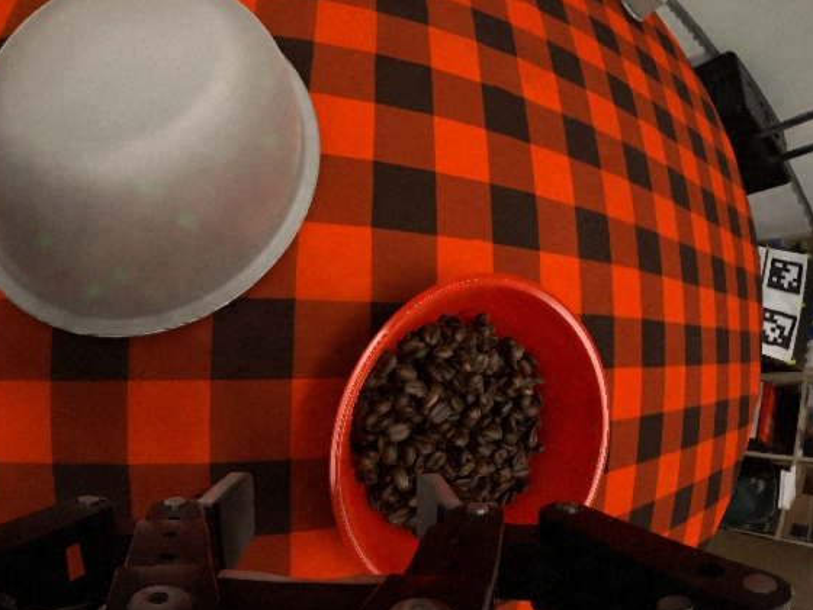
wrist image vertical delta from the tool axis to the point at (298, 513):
down by 32 mm
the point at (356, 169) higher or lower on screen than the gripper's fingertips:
higher
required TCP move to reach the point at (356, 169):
right by 8 mm, up by 152 mm, forward by 88 mm
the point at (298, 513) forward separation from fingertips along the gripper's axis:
80 mm
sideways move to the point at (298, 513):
left by 22 mm
